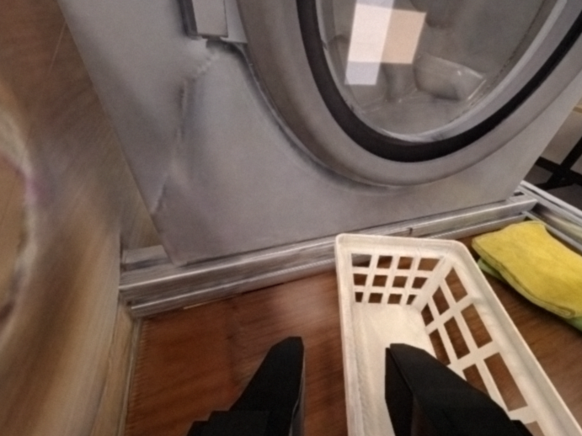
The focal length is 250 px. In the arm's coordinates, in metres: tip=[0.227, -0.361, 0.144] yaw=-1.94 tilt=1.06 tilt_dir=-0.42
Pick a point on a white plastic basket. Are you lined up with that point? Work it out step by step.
White plastic basket: pixel (373, 320)
Spot straight below the gripper: (317, 418)
Error right in the picture: about 0.046 m
Error up in the picture: about 0.064 m
Picture right, in the arm's axes = (cos(yaw), sin(yaw)) = (cos(-1.94), sin(-1.94)) = (-0.361, -0.933)
Picture up, in the arm's axes = (-sin(yaw), cos(yaw)) = (0.933, -0.361)
Move = error right * picture right + error up * picture up = 0.046 * (-0.361, -0.933) + 0.064 * (0.933, -0.361) = (0.043, -0.066) m
Target = tip + move = (0.227, -0.361) + (0.043, -0.066) = (0.270, -0.427) m
Distance to move = sqrt(0.043^2 + (-0.066)^2) = 0.079 m
Lined up (within 0.02 m)? 0.079 >= 0.02, so no
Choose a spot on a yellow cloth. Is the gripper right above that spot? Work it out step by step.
Yellow cloth: pixel (545, 259)
Spot straight below the gripper: (317, 418)
Error right in the picture: about 0.232 m
Error up in the picture: about 0.131 m
Picture right, in the arm's axes = (cos(yaw), sin(yaw)) = (cos(-1.94), sin(-1.94)) = (-0.361, -0.933)
Picture up, in the arm's axes = (-sin(yaw), cos(yaw)) = (0.933, -0.361)
Move = error right * picture right + error up * picture up = 0.232 * (-0.361, -0.933) + 0.131 * (0.933, -0.361) = (0.038, -0.264) m
Target = tip + move = (0.227, -0.361) + (0.038, -0.264) = (0.265, -0.625) m
Distance to move = sqrt(0.038^2 + (-0.264)^2) = 0.267 m
Lined up (within 0.02 m)? 0.267 >= 0.02, so no
